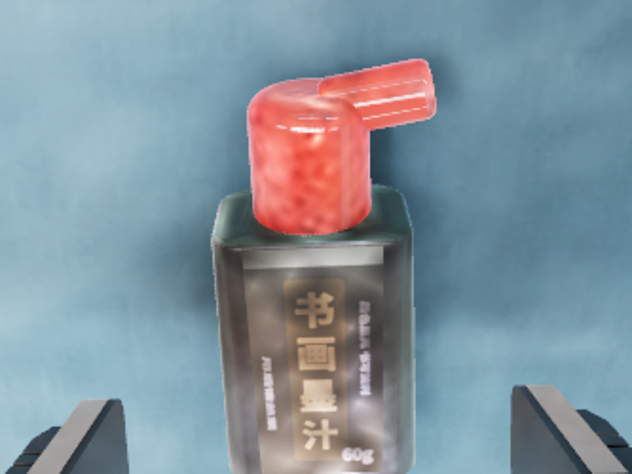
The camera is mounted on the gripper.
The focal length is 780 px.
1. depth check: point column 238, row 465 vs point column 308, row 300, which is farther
point column 238, row 465
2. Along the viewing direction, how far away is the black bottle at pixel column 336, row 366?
17.8 centimeters
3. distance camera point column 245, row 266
16.5 centimeters
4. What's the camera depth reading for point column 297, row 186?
15.9 centimeters
